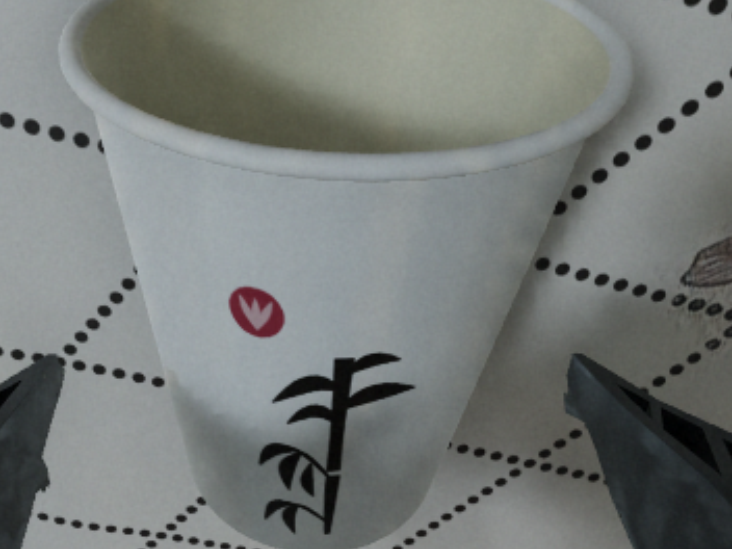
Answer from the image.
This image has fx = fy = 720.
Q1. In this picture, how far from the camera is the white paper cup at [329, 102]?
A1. 14.0 centimetres, roughly.

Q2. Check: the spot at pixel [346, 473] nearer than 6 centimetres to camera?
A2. No.

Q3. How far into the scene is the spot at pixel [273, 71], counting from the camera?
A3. Looks like 13.5 centimetres.

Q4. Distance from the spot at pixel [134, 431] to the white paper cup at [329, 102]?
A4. roughly 10.0 centimetres

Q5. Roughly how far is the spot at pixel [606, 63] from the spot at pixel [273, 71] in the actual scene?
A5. Around 6.0 centimetres, point to point.

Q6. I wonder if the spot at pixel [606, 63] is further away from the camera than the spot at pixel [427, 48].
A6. No.

